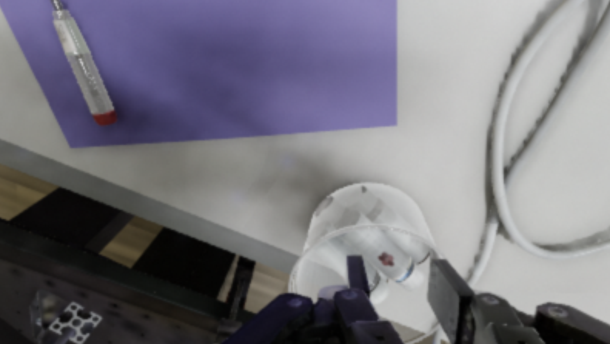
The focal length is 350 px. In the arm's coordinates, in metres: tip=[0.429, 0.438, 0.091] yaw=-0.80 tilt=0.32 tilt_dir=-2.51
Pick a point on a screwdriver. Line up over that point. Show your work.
Screwdriver: pixel (85, 71)
Going straight down, the gripper lands at: (377, 164)
Error right in the picture ≈ -0.201 m
Error up in the picture ≈ 0.068 m
Picture right, in the arm's axes = (cos(yaw), sin(yaw)) = (cos(-0.80), sin(-0.80)) = (0.697, -0.717)
Picture up, in the arm's axes = (-sin(yaw), cos(yaw)) = (0.717, 0.697)
Move = error right × picture right + error up × picture up = -0.201 × (0.697, -0.717) + 0.068 × (0.717, 0.697) = (-0.091, 0.192) m
Target = tip + move = (0.429, 0.438) + (-0.091, 0.192) = (0.338, 0.630) m
Distance to move = √((-0.091)² + 0.192²) = 0.212 m
Already lined up (within 0.02 m)? 0.212 ≥ 0.02, so no
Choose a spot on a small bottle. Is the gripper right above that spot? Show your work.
Small bottle: pixel (390, 252)
Going straight down, the gripper lands at: (377, 164)
Error right in the picture ≈ 0.011 m
Error up in the picture ≈ -0.049 m
Picture right, in the arm's axes = (cos(yaw), sin(yaw)) = (cos(-0.80), sin(-0.80)) = (0.697, -0.717)
Picture up, in the arm's axes = (-sin(yaw), cos(yaw)) = (0.717, 0.697)
Move = error right × picture right + error up × picture up = 0.011 × (0.697, -0.717) + (-0.049) × (0.717, 0.697) = (-0.027, -0.042) m
Target = tip + move = (0.429, 0.438) + (-0.027, -0.042) = (0.402, 0.396) m
Distance to move = √((-0.027)² + (-0.042)²) = 0.050 m
Lined up (within 0.02 m)? 0.050 ≥ 0.02, so no
